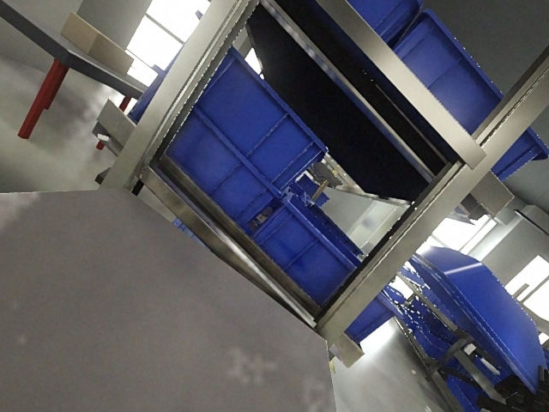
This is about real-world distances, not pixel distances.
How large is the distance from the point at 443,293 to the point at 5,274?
41.76 inches

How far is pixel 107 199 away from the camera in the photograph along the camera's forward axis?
1.385ft

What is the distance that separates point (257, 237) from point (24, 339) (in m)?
0.411

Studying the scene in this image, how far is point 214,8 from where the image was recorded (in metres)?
0.426

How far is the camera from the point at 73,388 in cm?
18.8

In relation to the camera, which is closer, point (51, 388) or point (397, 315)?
point (51, 388)

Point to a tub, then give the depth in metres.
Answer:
(469, 293), 0.430 metres

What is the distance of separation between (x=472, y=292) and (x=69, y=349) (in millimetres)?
704

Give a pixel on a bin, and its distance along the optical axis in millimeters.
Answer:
[258,130], 529 millimeters

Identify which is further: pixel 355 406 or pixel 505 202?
pixel 355 406

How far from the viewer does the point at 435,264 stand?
0.473 meters

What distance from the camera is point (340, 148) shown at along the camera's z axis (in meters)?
0.949

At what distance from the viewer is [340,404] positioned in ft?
4.461

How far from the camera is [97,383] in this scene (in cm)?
19.9

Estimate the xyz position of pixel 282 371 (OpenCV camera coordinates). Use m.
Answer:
(0.017, 0.272, 0.327)

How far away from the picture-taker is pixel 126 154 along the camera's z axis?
0.487 m

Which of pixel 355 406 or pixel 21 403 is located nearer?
pixel 21 403

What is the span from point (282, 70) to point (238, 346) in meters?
0.884

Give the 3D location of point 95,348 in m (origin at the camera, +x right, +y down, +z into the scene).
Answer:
(-0.182, 0.147, 0.220)
